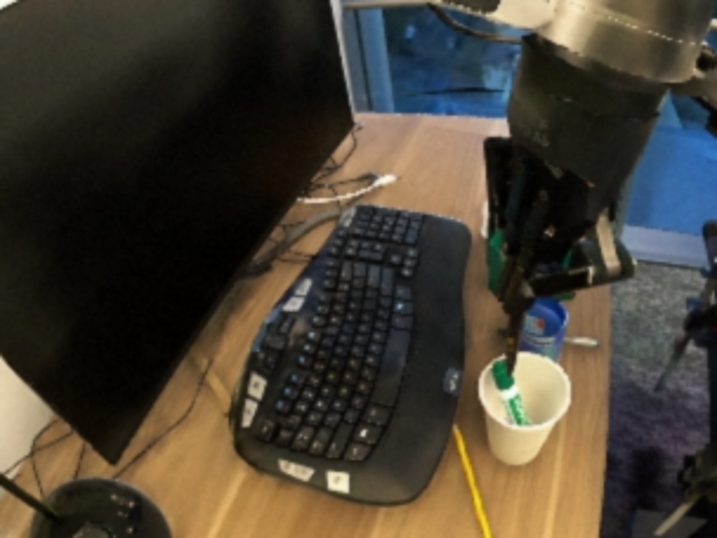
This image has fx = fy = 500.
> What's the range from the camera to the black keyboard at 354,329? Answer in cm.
61.8 cm.
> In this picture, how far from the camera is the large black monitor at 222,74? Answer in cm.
55.9 cm.
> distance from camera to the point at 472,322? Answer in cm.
65.3 cm.
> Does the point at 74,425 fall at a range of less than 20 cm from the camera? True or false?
False.
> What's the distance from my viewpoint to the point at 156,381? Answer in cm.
52.1 cm.
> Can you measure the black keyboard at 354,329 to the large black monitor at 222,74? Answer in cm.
35.1 cm.
